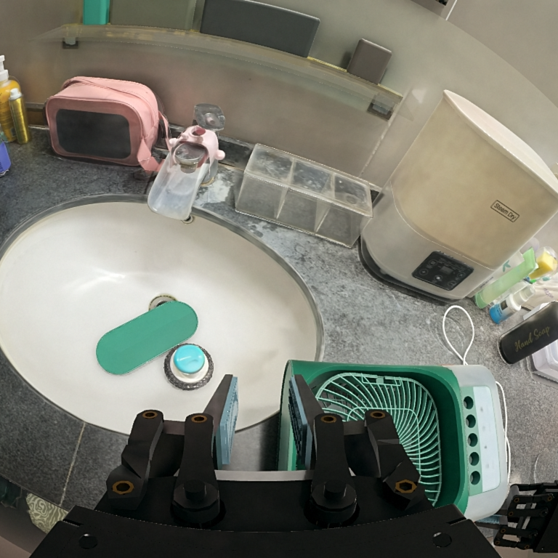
How far is the sterilizer at (503,208) laterally from where the fingertips are in cm?
32 centimeters to the right
Work out how far left or right the clear plastic box at (278,161) is from the claw. Measure in cm.
3 centimeters to the right
what is distance of the sterilizer at (503,208) to the camera
Measure in cm.
32 centimeters
Moving forward 29 centimeters along where it's aimed, does the hand stay short of the green rounded plate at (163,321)? Reply YES or NO.
YES
Sideways distance, fingertips to the green rounded plate in cm?
18 centimeters to the left
Tell me the horizontal and vertical moves to align the end effector with the spot at (412,282). Measure in cm.
25 centimeters to the right / 5 centimeters up
gap between jaw tips and the spot at (65,368) in cm?
44 centimeters
